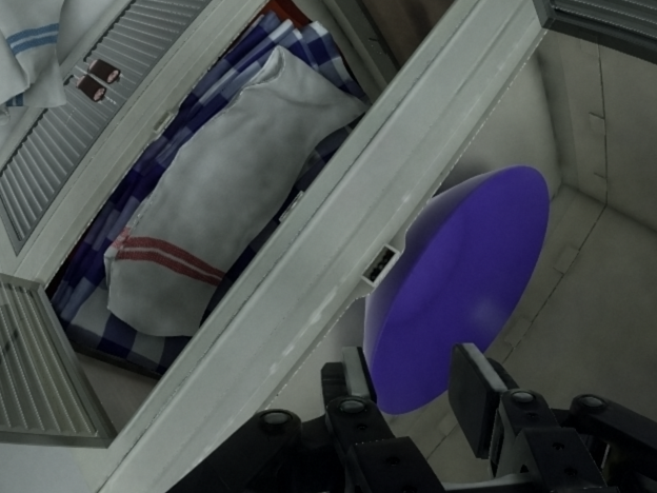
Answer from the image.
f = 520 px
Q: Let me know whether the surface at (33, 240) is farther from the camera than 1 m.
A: nope
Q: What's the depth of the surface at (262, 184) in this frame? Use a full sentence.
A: The z-distance from the camera to the surface at (262, 184) is 0.544 m.
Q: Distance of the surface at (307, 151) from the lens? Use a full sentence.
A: The camera depth at the surface at (307, 151) is 0.559 m.
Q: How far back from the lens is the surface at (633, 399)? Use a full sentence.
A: Relative to the camera, the surface at (633, 399) sits at a depth of 0.408 m.
